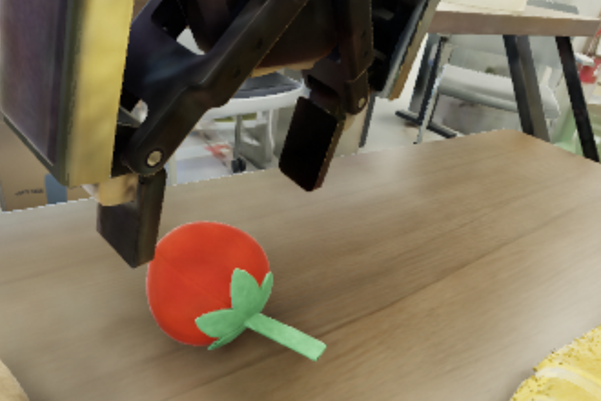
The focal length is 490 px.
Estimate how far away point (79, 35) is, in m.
0.088
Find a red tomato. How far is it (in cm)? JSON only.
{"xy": [213, 298], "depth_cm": 18.8}
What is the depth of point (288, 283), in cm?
26.0
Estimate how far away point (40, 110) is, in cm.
10.0
